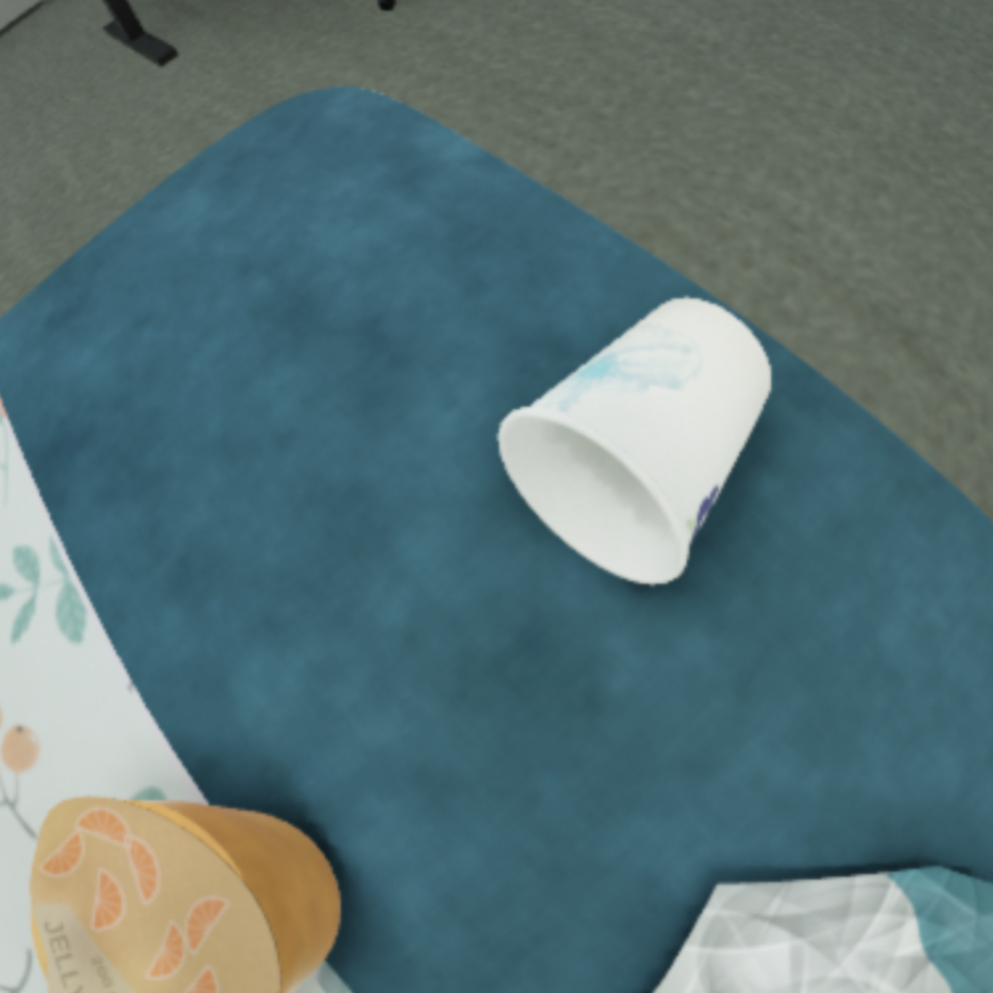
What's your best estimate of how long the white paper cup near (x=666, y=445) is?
Roughly 8.6 cm at its longest.
